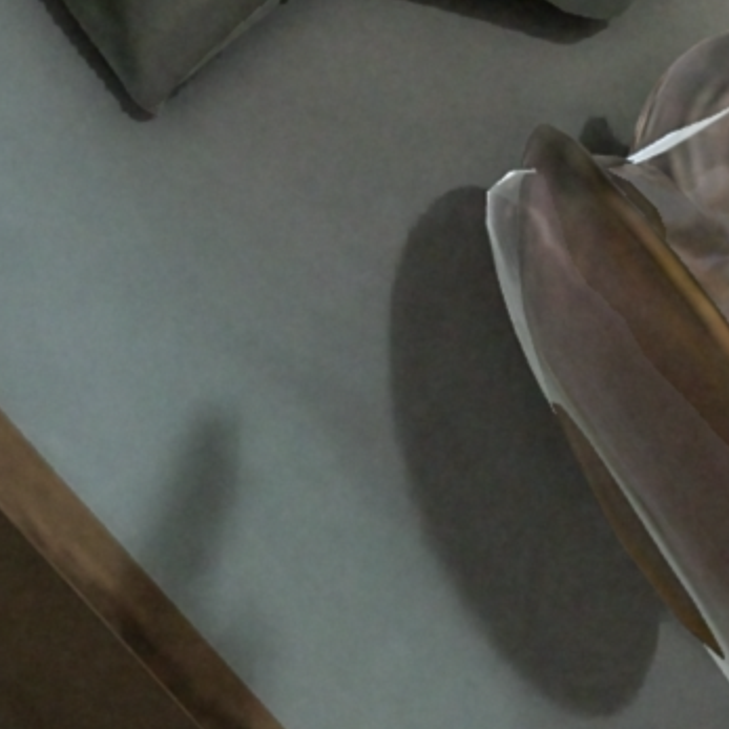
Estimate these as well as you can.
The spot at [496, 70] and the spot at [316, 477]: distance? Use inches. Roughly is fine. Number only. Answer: 3
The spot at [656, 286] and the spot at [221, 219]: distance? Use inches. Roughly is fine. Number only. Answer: 4
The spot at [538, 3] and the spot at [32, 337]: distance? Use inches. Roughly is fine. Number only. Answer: 5
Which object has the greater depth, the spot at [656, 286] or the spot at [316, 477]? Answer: spot at [316, 477]
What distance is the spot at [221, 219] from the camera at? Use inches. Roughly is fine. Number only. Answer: 10
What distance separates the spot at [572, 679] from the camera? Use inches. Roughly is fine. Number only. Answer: 11
